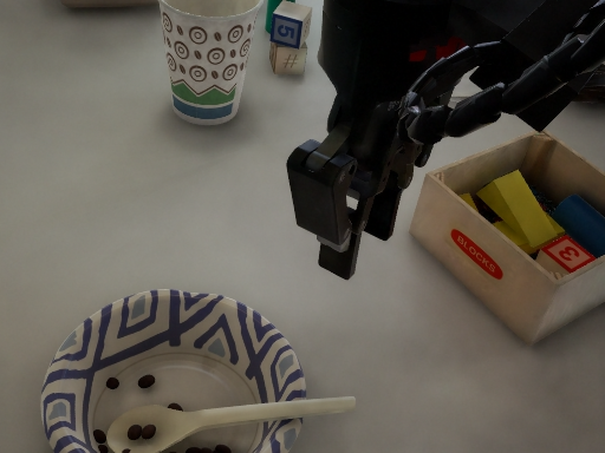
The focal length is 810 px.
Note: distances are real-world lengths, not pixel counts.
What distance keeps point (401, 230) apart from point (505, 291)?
10.6 centimetres

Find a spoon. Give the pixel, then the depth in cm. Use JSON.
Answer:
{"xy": [170, 434], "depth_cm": 47.2}

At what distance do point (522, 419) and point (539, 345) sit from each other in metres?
0.068

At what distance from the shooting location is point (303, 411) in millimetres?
457

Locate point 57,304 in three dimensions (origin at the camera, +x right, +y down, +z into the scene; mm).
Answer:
(-167, 53, 548)

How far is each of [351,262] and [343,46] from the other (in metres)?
0.134

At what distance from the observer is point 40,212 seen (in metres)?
0.610

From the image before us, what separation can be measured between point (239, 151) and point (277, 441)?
0.308 m

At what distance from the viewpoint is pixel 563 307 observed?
559 millimetres

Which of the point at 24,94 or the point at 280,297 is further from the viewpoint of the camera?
the point at 24,94

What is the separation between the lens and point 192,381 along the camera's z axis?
513mm

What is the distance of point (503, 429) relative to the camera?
20.35 inches

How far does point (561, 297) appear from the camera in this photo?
0.545 m

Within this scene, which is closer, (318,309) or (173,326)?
(173,326)

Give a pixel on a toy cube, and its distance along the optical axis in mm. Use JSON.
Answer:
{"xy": [296, 31], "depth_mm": 754}

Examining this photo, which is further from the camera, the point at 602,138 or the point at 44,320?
the point at 602,138

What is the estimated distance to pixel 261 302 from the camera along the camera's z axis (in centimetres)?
57.1

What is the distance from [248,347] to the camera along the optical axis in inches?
20.22

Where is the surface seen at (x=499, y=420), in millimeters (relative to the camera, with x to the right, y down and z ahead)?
(127, 126, 522)
